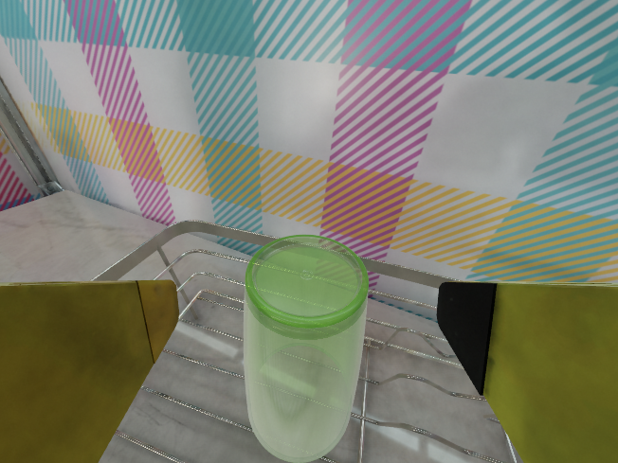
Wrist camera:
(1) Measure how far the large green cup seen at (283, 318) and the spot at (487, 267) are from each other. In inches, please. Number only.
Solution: 10.1
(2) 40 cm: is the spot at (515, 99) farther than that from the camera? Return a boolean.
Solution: False
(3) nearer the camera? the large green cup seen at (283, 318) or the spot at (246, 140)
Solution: large green cup seen at (283, 318)
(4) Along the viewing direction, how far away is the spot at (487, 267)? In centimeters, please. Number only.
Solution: 25.5
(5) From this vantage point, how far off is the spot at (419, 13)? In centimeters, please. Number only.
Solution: 17.4
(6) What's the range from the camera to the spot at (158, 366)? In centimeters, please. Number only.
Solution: 23.3
